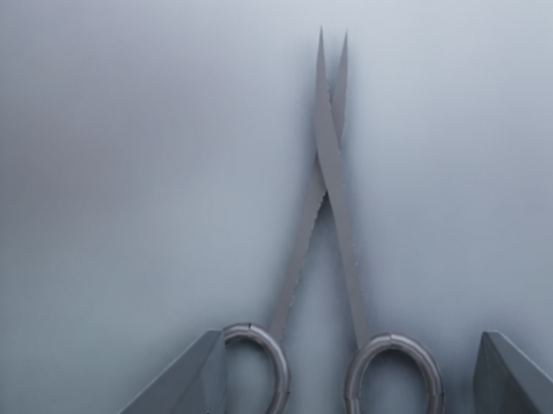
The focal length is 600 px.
finger-to-small scissors gap: 1.3 inches
finger-to-spot at (325,143) gap: 1.6 inches
